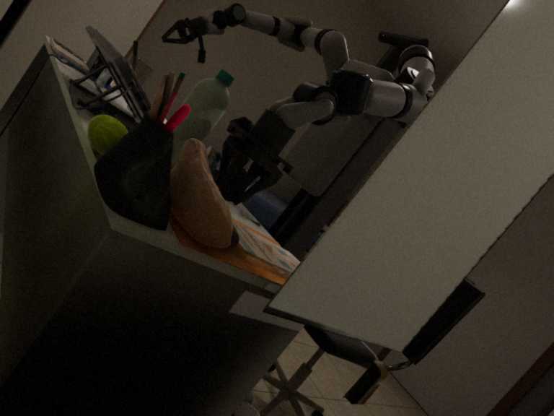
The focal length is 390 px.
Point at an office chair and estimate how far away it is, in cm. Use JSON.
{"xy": [350, 353], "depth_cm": 151.2}
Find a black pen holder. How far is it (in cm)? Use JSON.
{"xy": [143, 184], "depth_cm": 44.8}
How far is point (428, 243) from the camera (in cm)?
73.7
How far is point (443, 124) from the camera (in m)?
0.58
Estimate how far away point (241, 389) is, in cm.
70.4
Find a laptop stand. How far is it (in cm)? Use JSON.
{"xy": [87, 102], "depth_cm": 73.4}
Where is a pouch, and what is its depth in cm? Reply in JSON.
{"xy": [213, 217], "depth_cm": 46.1}
